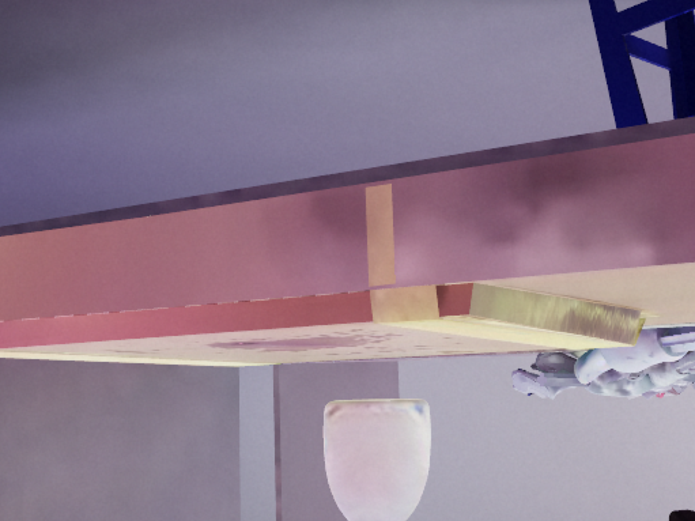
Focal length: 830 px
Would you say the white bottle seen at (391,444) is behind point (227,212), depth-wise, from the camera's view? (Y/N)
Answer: Y
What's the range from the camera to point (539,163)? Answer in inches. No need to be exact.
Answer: 7 inches
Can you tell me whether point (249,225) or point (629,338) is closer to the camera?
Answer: point (249,225)
